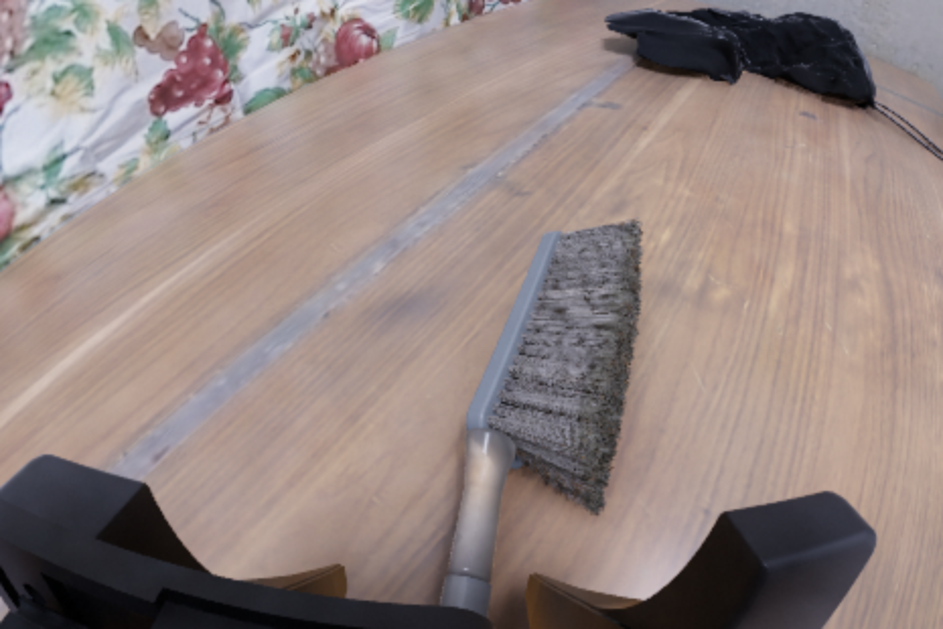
The grey brush at 570,402 is the target. How far do I shift sideways and vertically to align? Use centimetres.
=> 4.8 cm right and 4.0 cm up.
how far ahead along the gripper direction is the grey brush at 570,402
Use centimetres.
=> The grey brush at 570,402: 4.7 cm.
I need the distance from the fingertips to the spot at 264,394. Use centimetres.
=> I'd put it at 12.1 cm.
how much do i slide the jaws over and up or down so they're lined up on the spot at 37,110
Use centimetres.
=> 32.8 cm left and 17.9 cm up, roughly.
Ignoring left-right and up-down, how far ahead of the fingers along the approach axis is the spot at 37,110? Use centimetres.
=> About 19.7 cm, forward only.
